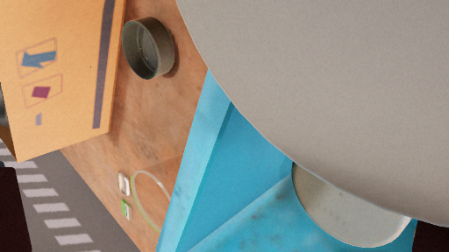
The arm's lateral step to align the jaws with the spot at pixel (198, 247) is 21 mm to the left.
The remaining forward travel before the fingers are even with the spot at pixel (198, 247) is 193 mm.
The arm's lateral step to align the jaws with the spot at pixel (241, 33) is 4 mm to the right.
